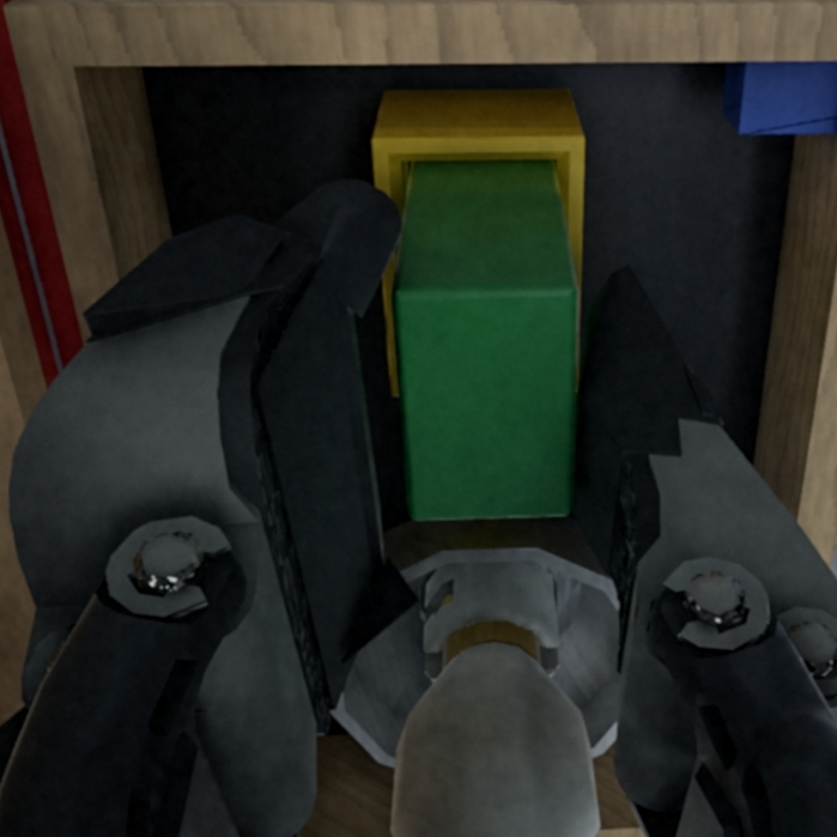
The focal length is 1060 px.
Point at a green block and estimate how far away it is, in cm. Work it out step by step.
Location: (453, 331)
Opposite edges: (394, 341), (577, 338)
Apparent size = sqrt((577 - 394)**2 + (341 - 338)**2) = 183 px
True size ~ 1.9 cm
Distance = focal length * true size / apparent size = 1060 * 1.9 / 183 = 11.0 cm
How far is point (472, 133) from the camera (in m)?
0.136
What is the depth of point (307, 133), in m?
0.155
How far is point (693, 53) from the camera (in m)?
0.128
